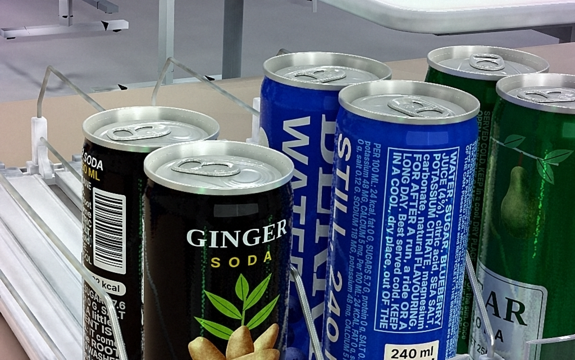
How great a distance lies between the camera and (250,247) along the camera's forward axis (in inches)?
16.33

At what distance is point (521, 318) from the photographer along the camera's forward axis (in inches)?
19.43

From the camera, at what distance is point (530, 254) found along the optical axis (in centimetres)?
48.4

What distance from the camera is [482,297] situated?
488 mm

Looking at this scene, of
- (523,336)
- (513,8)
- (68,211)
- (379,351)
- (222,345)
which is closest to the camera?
(222,345)

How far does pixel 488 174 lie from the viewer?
1.627 ft

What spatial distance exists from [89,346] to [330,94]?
0.14 meters

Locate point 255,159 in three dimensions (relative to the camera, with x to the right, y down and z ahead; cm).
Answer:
(-1.1, -0.7, 45.0)

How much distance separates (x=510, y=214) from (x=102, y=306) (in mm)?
160

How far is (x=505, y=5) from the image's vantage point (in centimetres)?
131.2

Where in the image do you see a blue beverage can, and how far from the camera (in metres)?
(375, 307), 0.457 metres

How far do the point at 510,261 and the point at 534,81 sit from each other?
0.08 metres

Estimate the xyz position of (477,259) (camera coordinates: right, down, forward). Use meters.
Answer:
(0.078, 0.033, 0.514)

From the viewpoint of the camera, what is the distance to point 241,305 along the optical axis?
1.380ft

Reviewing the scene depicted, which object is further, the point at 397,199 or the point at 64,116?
the point at 64,116

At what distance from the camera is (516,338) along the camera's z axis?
0.50 meters

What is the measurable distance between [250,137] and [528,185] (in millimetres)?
427

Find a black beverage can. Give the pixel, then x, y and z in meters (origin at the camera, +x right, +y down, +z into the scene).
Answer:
(237, 273), at (-0.016, 0.031, 0.416)

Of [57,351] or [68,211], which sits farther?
[68,211]
